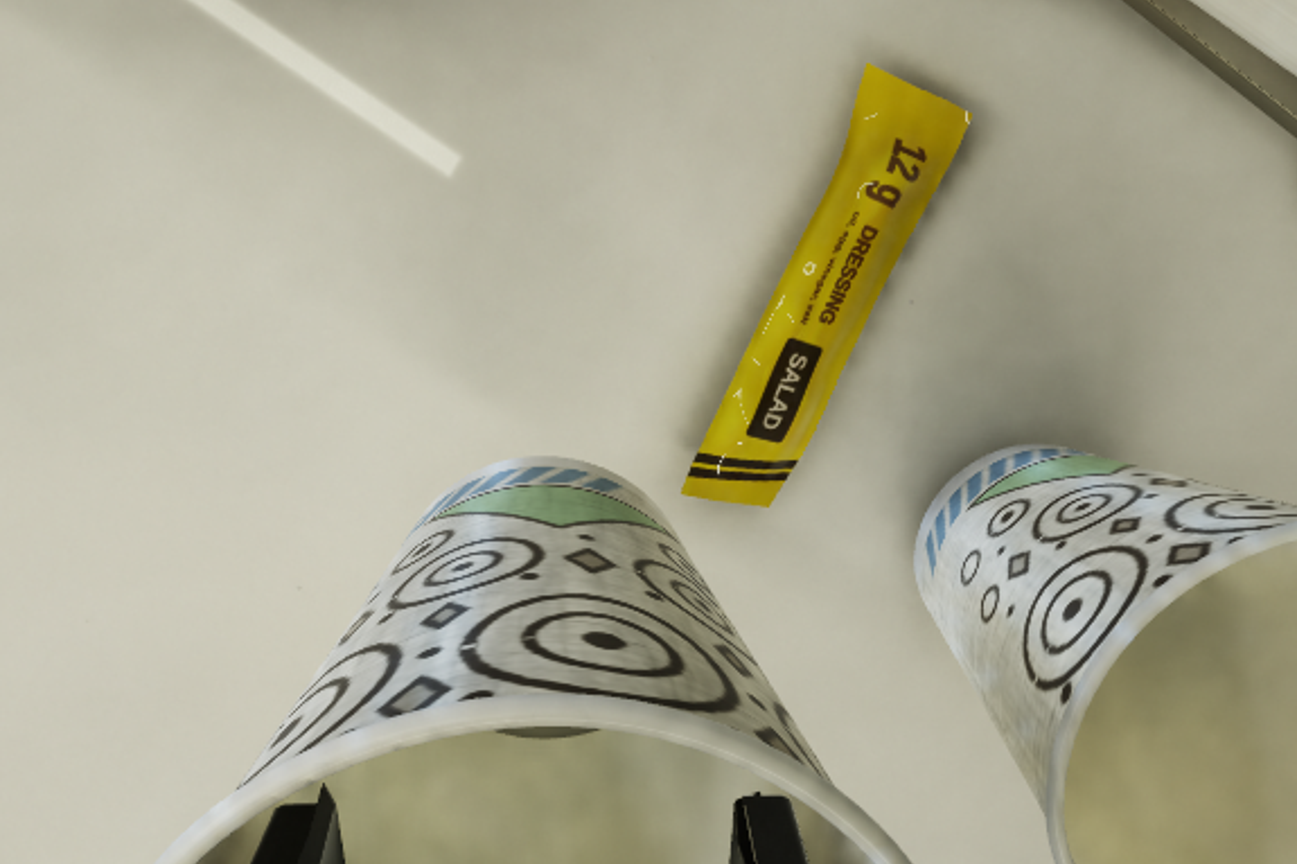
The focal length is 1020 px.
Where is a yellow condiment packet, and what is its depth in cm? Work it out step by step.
Pixel: (795, 364)
Edges: (738, 502), (920, 88)
Size in pixels = √((920 − 738)² + (502 − 88)²) = 452 px
Physical size ≈ 10.8 cm
Distance from the camera = focal length × physical size ÷ size in pixels = 1020 × 10.8 ÷ 452 = 24.4 cm
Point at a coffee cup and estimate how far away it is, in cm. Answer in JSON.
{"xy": [1232, 831], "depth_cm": 21.3}
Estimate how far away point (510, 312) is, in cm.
25.9
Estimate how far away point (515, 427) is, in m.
0.267
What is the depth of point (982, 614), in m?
0.218
